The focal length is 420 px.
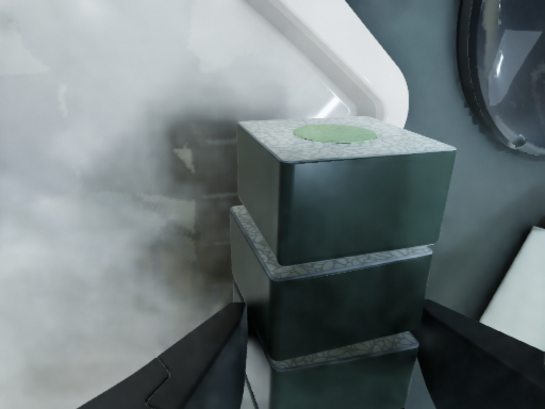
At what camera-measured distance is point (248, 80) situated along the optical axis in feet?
0.424

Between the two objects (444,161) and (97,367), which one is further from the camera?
(97,367)

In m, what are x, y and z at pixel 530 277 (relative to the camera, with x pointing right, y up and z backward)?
(0.116, -0.033, -0.187)

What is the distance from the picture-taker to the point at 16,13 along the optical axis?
10.5 cm

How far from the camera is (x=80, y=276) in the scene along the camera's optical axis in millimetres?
138

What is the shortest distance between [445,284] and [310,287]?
0.452 feet

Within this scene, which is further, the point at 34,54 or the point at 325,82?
the point at 325,82

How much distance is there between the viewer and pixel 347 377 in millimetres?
95

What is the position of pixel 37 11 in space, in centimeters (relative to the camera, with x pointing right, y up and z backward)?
(-6.0, 4.9, -10.6)

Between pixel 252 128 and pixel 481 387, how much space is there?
6.9cm

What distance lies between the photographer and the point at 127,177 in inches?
5.12

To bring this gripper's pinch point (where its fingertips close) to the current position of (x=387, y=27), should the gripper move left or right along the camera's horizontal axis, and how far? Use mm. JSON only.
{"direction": "right", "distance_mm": 26}

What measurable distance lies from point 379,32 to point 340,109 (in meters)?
0.028

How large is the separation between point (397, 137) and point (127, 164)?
8.1cm

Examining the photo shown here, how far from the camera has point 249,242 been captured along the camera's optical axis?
94 millimetres

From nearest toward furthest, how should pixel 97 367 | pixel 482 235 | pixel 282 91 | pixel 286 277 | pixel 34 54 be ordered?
pixel 286 277 < pixel 34 54 < pixel 282 91 < pixel 97 367 < pixel 482 235

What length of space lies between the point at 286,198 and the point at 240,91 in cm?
6.7

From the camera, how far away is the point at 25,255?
13.0 cm

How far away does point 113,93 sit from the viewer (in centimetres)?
11.9

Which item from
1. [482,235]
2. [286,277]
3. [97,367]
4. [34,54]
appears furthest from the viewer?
[482,235]

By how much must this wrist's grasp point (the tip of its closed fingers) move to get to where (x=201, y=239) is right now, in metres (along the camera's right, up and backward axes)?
(-0.037, 0.018, -0.038)

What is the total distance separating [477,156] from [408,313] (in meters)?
0.104

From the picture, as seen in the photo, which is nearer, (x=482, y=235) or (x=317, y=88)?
(x=317, y=88)

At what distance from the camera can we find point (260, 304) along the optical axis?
9.1cm

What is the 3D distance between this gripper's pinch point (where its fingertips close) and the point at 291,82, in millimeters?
74

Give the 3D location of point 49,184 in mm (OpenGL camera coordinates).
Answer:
(-66, 6, -124)

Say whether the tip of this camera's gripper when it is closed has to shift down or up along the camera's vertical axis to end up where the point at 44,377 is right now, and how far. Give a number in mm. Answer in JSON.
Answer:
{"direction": "down", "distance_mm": 32}
